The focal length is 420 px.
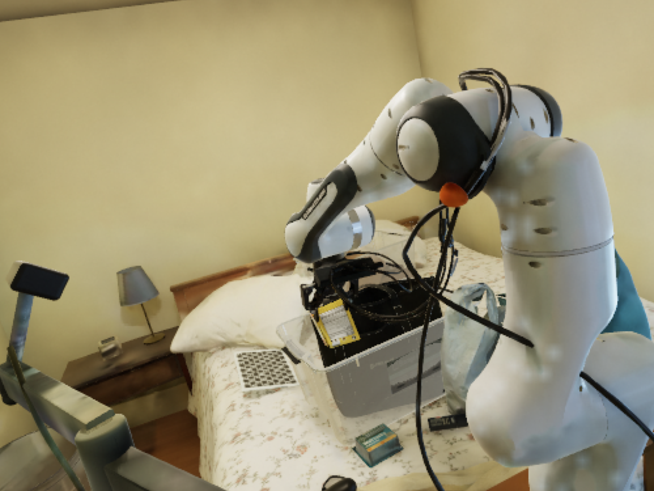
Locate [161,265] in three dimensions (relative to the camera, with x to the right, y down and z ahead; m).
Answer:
(-1.045, 0.121, 2.704)

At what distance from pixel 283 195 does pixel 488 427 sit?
244.8 centimetres

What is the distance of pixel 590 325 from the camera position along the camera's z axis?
0.407m

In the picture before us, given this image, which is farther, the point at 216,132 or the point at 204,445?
the point at 216,132

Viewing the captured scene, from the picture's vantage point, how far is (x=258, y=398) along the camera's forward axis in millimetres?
1430

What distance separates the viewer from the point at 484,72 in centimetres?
45.6

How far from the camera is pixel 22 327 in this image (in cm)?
47.8

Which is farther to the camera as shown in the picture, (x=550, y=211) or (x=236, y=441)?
(x=236, y=441)

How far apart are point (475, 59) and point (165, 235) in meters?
2.106

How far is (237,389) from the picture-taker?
59.94 inches

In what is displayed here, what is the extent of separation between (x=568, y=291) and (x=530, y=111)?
20.2 centimetres

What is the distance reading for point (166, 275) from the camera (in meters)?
2.724

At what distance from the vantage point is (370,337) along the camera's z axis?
3.997 feet

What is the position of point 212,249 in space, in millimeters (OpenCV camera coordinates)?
(-742, 22, 2755)

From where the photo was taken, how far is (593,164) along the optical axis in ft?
1.264

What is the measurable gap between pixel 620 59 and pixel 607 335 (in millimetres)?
1406

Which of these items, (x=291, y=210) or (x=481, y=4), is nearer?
(x=481, y=4)

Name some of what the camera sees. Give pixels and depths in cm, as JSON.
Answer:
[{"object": "yellow package", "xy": [340, 333], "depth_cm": 99.4}, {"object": "checkerboard calibration board", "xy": [268, 373], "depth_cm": 153.1}, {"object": "bedside lamp", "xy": [134, 284], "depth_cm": 248.7}]
